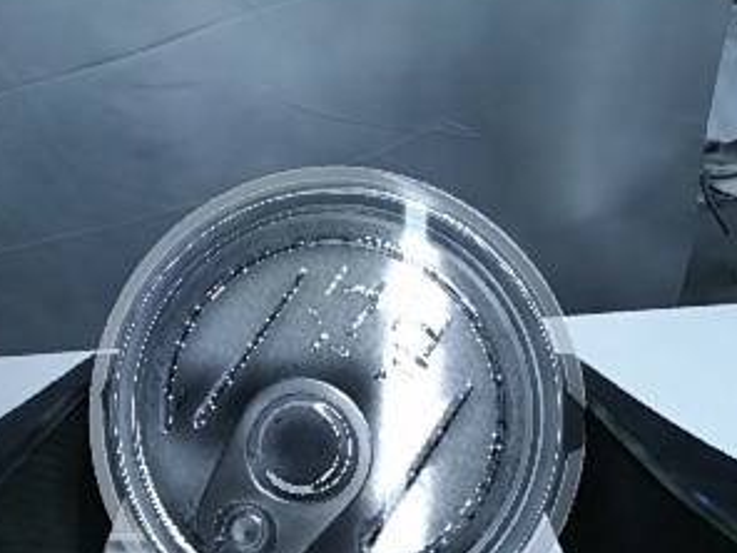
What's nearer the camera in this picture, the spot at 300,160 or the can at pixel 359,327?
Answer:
can at pixel 359,327
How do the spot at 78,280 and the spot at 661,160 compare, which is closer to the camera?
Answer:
spot at 661,160
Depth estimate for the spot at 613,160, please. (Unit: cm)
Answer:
82.4
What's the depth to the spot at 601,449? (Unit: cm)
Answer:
9.9
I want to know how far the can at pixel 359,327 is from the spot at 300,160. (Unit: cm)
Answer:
87.2
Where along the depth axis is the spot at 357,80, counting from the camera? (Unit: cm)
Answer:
87.3
